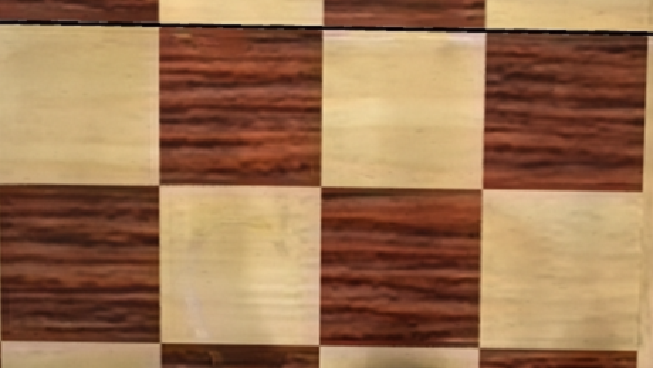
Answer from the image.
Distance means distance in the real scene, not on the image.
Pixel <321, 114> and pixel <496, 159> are three centimetres apart.
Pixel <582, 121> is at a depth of eighteen centimetres.
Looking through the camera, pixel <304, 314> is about eighteen centimetres away.
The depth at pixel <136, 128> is eighteen centimetres.
